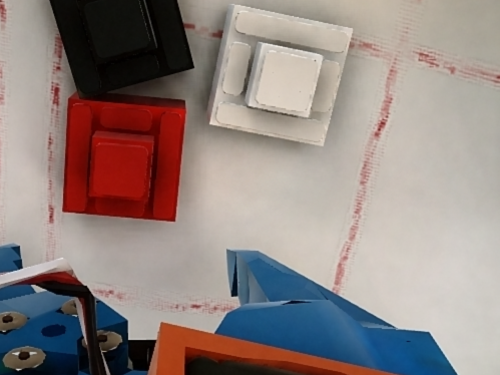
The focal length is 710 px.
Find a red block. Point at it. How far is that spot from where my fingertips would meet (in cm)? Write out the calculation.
Where the fingertips would meet: at (163, 255), depth ≈ 17.8 cm
Red block: at (129, 164), depth ≈ 18.4 cm
Ahead = object depth - fingertip depth = 18.4 - 17.8 = 0.6 cm
Right of the fingertips ≈ -0.9 cm
Down from the fingertips ≈ -2.3 cm
Total distance = sqrt(ahead^2 + right^2 + down^2) = sqrt(0.6^2 + (-0.9)^2 + (-2.3)^2) = 2.5 cm
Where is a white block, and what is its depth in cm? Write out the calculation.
Pixel: (291, 72)
Edges: (216, 63), (337, 88)
Apparent span = sqrt((337 - 216)^2 + (88 - 63)^2) = 124 px
Real span ≈ 3.3 cm
Distance = focal length * real span / apparent span = 710 * 3.3 / 124 = 18.9 cm
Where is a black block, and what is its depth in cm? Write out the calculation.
Pixel: (103, 47)
Edges: (61, 38), (179, 6)
Apparent span = sqrt((179 - 61)^2 + (38 - 6)^2) = 122 px
Real span ≈ 3.2 cm
Distance = focal length * real span / apparent span = 710 * 3.2 / 122 = 18.6 cm
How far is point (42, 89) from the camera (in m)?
0.209
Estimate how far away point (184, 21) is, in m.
0.204
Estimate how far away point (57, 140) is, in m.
0.214
